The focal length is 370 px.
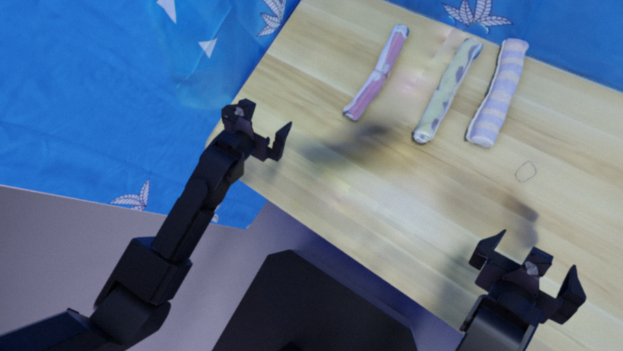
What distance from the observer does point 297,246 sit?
5.390 feet

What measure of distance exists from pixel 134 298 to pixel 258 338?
79.8 centimetres

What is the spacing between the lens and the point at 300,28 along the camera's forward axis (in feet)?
3.316

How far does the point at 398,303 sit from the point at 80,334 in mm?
1234

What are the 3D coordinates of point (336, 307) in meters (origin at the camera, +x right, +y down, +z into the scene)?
(0.085, 0.452, 1.321)

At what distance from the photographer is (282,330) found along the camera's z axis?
1345mm

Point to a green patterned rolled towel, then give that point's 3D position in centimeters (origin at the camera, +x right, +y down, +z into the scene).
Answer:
(425, 129), at (25.0, -10.2, 84.4)

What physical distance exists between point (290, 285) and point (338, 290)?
0.177 m

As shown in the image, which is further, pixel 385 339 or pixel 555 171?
pixel 385 339

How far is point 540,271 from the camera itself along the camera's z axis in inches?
20.30

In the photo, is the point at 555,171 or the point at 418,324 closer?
the point at 555,171

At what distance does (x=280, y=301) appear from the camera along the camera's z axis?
136.7cm

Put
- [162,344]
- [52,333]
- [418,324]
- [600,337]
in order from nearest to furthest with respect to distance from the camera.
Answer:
[52,333], [600,337], [418,324], [162,344]

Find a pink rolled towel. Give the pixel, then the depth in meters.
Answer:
(399, 30), 0.906 meters

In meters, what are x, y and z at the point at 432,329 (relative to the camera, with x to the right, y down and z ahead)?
(0.449, 0.577, 1.468)

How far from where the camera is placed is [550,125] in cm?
82.5

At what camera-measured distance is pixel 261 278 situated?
1.399 meters

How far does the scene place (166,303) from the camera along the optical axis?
68.8 cm

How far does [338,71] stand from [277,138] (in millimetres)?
323
